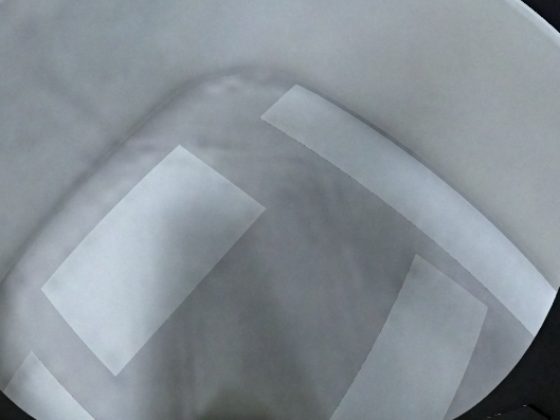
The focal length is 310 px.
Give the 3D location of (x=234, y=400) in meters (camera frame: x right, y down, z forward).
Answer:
(-0.015, 0.069, 0.099)

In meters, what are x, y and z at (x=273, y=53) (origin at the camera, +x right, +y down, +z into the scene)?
(-0.001, -0.084, 0.154)

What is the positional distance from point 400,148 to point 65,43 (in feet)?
0.517

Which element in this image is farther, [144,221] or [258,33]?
[258,33]

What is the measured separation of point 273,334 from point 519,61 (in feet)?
0.494

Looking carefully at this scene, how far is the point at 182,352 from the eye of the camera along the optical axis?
4.07 inches

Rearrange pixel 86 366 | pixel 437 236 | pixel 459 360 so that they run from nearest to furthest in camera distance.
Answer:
1. pixel 86 366
2. pixel 459 360
3. pixel 437 236

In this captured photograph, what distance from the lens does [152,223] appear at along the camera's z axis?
4.82 inches

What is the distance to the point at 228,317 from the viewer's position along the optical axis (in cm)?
11.1

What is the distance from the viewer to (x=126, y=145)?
5.39 inches

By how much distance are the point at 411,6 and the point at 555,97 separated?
0.236 ft

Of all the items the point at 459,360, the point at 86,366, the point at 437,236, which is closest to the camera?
the point at 86,366

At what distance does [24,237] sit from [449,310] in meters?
0.194

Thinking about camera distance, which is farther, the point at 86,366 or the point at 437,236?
the point at 437,236

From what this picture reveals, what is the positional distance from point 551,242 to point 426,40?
4.85 inches

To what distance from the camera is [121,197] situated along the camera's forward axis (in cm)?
12.6

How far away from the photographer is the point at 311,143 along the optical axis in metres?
0.149

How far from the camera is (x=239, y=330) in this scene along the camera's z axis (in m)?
0.110

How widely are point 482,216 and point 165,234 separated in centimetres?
16.0

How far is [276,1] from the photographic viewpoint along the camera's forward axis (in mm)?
128

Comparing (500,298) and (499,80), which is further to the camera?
(500,298)

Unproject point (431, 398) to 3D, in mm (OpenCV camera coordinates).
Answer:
(68, 77, 106)

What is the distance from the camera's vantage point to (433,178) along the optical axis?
15.2 centimetres
